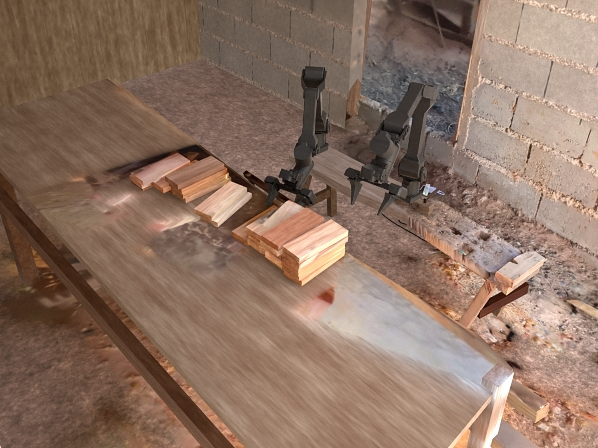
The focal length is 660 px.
Give me the depth of the point at (x=386, y=152).
=> 1.80 m.
Identify the one closer to the camera: the point at (x=354, y=171) or the point at (x=521, y=258).
=> The point at (x=354, y=171).
Compute the depth of the point at (x=204, y=175) in camera coordinates.
=> 2.23 m.
What's the camera depth reading for the point at (x=495, y=275)?
=> 2.43 m.
what depth is the point at (x=305, y=169) at
=> 2.19 m.
What's the camera depth reading for the point at (x=185, y=191)?
=> 2.19 m.
